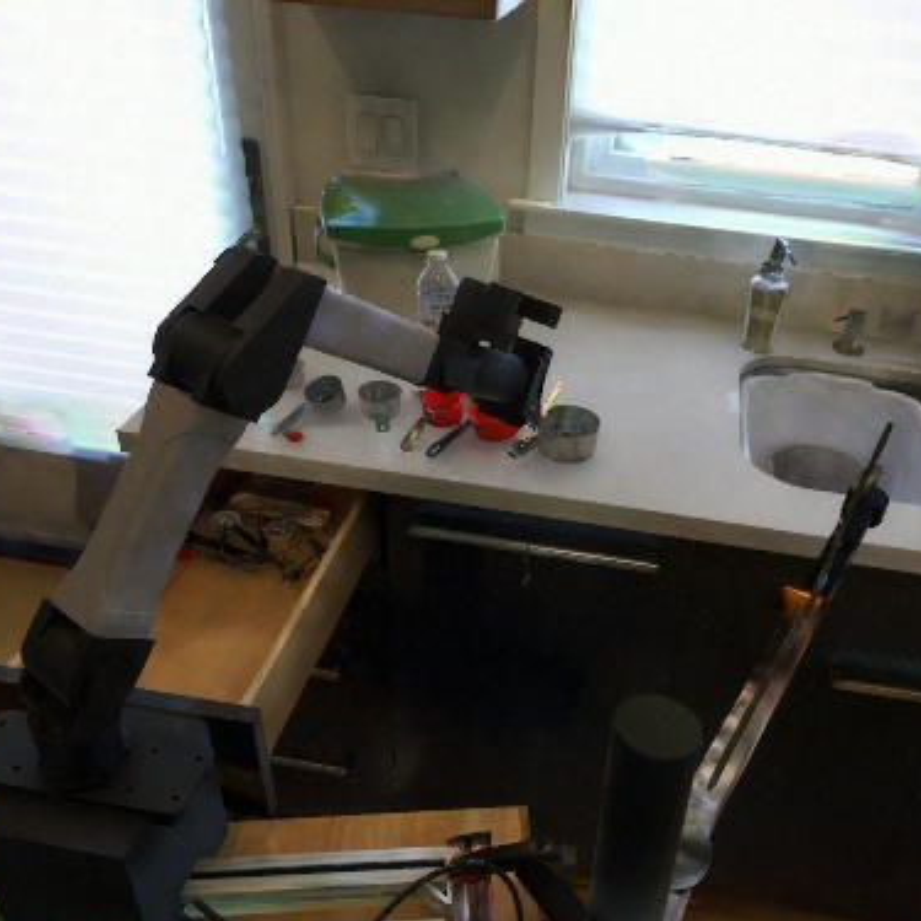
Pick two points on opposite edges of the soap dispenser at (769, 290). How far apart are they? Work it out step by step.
Real size ≈ 18.8 cm
Endpoints: (750, 350), (785, 240)
Size in pixels = √((785 − 750)² + (350 − 240)²) = 115 px
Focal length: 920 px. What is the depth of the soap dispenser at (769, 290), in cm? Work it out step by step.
Depth = focal length × real size ÷ size in pixels = 920 × 18.8 ÷ 115 = 150.4 cm
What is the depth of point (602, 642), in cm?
131.7
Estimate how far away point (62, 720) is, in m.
0.728
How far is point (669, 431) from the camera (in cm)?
132.2
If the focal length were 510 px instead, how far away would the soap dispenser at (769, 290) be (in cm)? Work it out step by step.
Depth = focal length × real size ÷ size in pixels = 510 × 18.8 ÷ 115 = 83.4 cm
